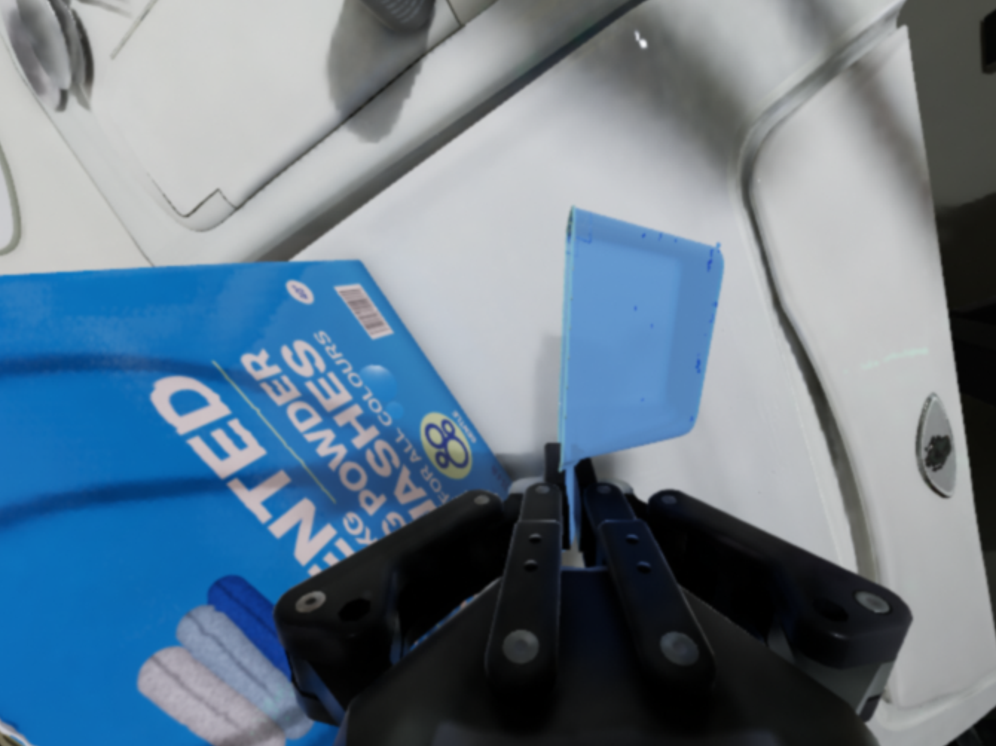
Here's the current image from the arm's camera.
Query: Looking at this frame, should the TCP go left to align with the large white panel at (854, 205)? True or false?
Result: false
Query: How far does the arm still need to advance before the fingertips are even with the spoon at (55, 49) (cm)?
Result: 16.8 cm
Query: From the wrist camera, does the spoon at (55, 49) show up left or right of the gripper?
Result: left
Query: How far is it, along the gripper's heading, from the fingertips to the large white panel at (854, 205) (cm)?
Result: 12.3 cm
